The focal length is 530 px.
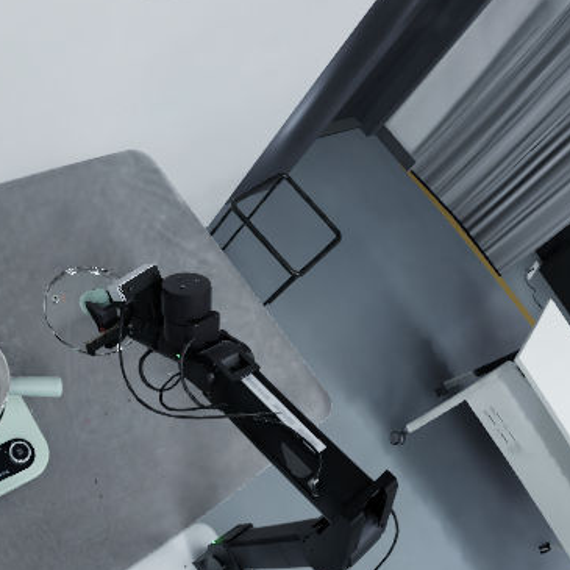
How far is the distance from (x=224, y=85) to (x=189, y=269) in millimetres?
492

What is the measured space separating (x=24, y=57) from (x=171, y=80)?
406 millimetres

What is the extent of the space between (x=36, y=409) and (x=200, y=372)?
1.318 ft

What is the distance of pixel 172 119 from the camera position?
1261mm

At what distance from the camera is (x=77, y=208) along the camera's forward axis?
1066 millimetres

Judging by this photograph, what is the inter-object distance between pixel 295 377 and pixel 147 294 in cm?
57.3

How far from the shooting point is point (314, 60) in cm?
147.5

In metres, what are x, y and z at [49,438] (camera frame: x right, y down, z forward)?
(-0.387, 0.264, 0.807)

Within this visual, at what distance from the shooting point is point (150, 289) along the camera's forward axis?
2.158 ft

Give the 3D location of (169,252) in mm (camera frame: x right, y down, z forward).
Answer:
(-252, -71, 1144)

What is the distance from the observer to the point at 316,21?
1278 millimetres

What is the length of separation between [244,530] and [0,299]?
0.587 meters

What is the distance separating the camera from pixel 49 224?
1009mm

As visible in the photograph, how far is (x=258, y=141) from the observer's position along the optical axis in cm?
174.2

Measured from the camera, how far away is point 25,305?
0.898 m

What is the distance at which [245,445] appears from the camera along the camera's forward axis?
3.306 ft

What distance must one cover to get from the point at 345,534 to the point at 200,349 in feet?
0.918

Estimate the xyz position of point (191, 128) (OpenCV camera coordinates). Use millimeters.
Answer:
(-247, -418, 1367)
